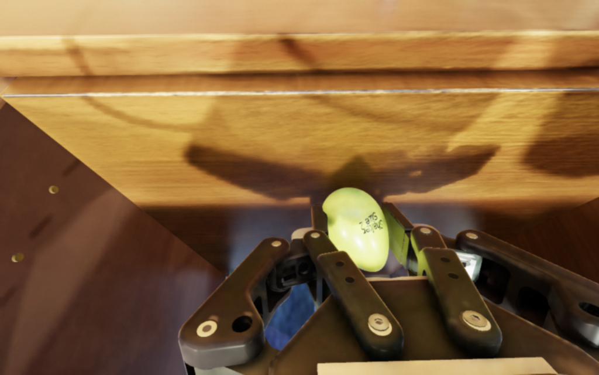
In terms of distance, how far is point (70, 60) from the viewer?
0.102 metres

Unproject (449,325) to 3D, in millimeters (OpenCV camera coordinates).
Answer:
(40, 37, 69)

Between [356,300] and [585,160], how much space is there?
0.542 ft

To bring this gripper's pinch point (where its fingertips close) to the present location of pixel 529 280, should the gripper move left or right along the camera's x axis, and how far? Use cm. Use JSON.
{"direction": "right", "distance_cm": 5.0}

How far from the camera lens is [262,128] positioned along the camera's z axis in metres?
0.119

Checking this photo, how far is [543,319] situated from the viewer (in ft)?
0.311

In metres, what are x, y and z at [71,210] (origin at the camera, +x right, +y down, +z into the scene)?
(-0.119, 0.012, 0.134)

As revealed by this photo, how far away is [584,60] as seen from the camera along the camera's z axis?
0.345ft

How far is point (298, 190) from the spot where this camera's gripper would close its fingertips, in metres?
0.038

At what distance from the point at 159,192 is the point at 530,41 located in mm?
202

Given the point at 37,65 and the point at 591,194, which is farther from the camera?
the point at 591,194

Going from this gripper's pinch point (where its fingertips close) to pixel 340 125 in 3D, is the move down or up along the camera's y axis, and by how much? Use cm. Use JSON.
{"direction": "up", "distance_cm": 4.7}

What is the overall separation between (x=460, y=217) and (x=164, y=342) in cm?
27.3

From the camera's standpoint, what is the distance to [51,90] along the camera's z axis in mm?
102

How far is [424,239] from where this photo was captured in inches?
4.47

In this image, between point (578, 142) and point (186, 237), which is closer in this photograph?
point (578, 142)

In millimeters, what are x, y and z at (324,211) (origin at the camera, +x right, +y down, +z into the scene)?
(15, 14, 154)

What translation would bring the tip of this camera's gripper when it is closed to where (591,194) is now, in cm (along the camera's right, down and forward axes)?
(17.1, -1.4, 1.1)

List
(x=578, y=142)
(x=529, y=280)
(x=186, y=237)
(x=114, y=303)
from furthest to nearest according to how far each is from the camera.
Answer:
1. (x=186, y=237)
2. (x=114, y=303)
3. (x=578, y=142)
4. (x=529, y=280)

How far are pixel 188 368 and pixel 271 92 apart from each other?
96 millimetres

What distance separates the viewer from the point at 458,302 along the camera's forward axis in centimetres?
7.4

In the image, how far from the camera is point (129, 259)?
0.588ft

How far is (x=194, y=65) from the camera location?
0.104m

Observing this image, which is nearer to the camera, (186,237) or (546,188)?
(546,188)

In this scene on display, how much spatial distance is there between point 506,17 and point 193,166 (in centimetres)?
15.5

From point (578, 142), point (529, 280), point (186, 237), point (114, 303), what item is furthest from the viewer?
point (186, 237)

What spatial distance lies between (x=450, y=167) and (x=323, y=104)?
0.090 metres
